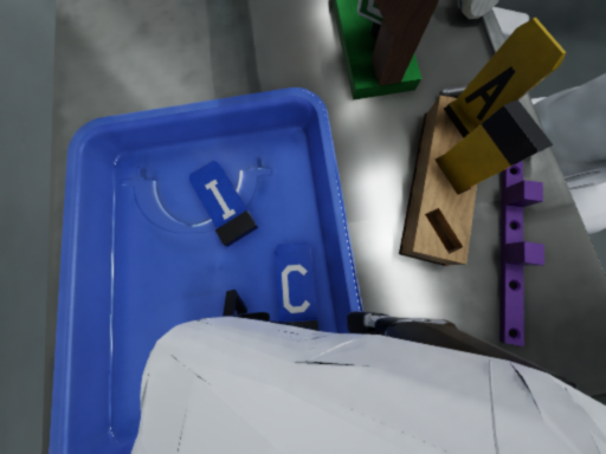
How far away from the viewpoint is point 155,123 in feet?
0.75

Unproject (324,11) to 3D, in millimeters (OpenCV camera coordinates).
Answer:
(27, -265, 278)

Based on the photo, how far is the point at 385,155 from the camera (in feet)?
0.79

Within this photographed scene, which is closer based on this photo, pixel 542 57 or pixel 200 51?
pixel 542 57

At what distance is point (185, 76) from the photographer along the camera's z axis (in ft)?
0.89

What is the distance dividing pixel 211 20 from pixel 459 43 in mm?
300

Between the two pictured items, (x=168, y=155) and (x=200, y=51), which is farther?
(x=200, y=51)

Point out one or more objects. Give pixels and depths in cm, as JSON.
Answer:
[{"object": "rack", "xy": [449, 227], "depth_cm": 19.6}, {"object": "purple bar", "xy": [510, 316], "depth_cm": 20.1}]

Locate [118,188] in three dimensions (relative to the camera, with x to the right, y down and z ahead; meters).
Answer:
(-0.199, -0.042, 0.245)

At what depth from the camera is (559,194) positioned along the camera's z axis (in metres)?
0.23

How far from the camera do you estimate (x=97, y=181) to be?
0.762ft

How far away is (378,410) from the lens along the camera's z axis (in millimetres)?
25

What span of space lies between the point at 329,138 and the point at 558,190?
0.23 meters

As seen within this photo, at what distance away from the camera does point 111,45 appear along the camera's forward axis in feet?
0.93

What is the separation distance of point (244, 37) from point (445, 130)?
25.7cm

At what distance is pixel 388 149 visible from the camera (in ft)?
0.79

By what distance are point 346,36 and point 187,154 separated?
0.22 meters
